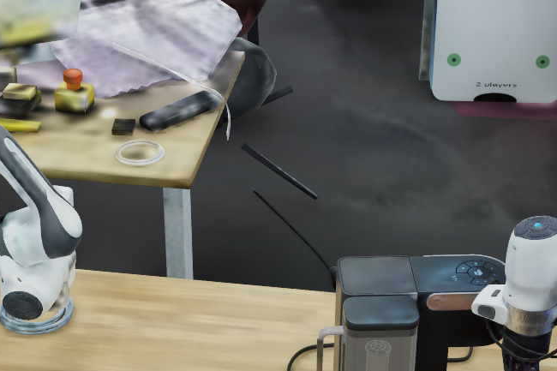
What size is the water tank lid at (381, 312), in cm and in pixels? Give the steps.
Actual size ≈ 12.1 cm
Edge pixels: (343, 314), (417, 312)
Size in the image = √((417 - 343)² + (314 - 312)²) = 74 px
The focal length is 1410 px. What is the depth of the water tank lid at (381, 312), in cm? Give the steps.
Distance = focal length × actual size / size in the image = 1410 × 12.1 / 74 = 230.6 cm
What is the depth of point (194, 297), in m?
2.876
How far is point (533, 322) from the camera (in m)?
2.179
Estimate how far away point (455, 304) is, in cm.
234.0
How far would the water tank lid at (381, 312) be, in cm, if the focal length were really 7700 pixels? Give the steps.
Distance = focal length × actual size / size in the image = 7700 × 12.1 / 74 = 1259.1 cm
